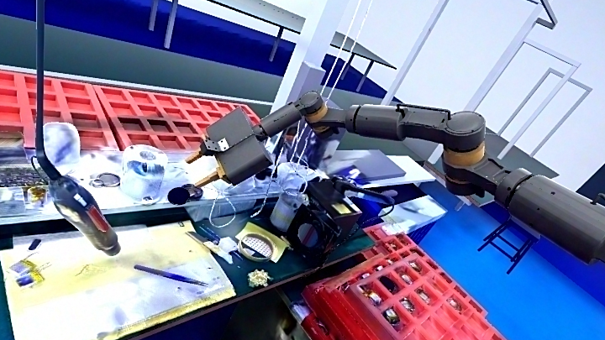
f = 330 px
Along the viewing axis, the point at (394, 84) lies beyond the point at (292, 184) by 1.244 metres.
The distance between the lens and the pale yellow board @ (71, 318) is 0.530 metres.
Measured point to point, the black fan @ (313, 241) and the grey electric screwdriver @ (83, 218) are 0.489 metres apart.
